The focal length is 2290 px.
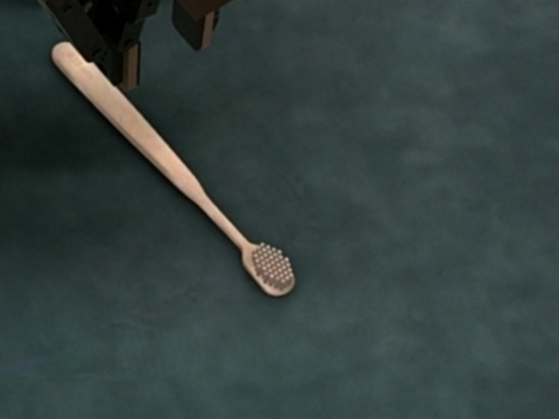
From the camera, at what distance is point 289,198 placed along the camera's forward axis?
116.2cm

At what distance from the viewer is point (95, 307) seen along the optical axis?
3.681 ft

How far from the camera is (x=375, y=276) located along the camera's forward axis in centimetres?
114.2

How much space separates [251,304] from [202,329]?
1.12 inches

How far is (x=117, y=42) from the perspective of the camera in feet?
3.36

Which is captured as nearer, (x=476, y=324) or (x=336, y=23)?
(x=476, y=324)

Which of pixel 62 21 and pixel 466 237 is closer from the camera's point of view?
pixel 62 21

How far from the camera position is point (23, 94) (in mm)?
1185

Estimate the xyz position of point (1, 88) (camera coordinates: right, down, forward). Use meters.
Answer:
(-0.145, -0.063, 1.186)

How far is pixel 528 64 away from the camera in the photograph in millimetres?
1216

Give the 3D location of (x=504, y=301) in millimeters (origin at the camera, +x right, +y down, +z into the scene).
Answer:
(111, 45, 1139)

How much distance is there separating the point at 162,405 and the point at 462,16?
0.28m

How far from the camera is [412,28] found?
122.4cm

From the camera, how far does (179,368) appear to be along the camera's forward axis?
3.633 ft

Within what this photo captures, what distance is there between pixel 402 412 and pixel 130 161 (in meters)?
0.19

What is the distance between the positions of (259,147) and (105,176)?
3.19 inches

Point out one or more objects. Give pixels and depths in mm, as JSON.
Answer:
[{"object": "toothbrush", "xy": [264, 274], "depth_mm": 1121}]
